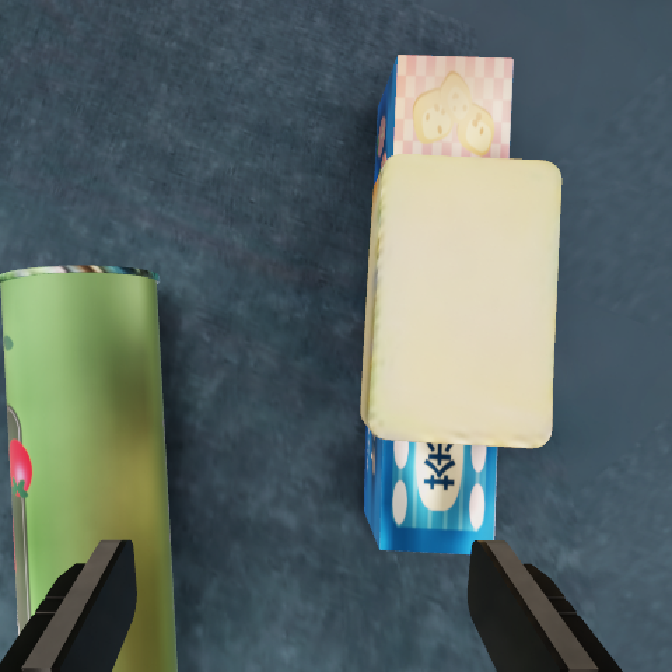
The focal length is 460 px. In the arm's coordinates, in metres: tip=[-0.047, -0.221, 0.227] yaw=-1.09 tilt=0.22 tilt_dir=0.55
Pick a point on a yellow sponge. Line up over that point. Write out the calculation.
Yellow sponge: at (490, 332)
Where the gripper would land: (297, 443)
Gap right in the image: about 0.074 m
Gap up in the image: about 0.060 m
Image right, in the arm's axes = (cos(yaw), sin(yaw)) = (cos(-1.09), sin(-1.09)) = (0.462, -0.887)
Image up, in the arm's axes = (-sin(yaw), cos(yaw)) = (0.887, 0.462)
Move = gap right * image right + gap up * image up = 0.074 * (0.462, -0.887) + 0.060 * (0.887, 0.462) = (0.087, -0.038) m
New position = tip + move = (-0.047, -0.221) + (0.087, -0.038) = (0.040, -0.259) m
Length of the move = sqrt(0.087^2 + (-0.038)^2) = 0.095 m
Lined up already (within 0.02 m)? 0.095 >= 0.02, so no
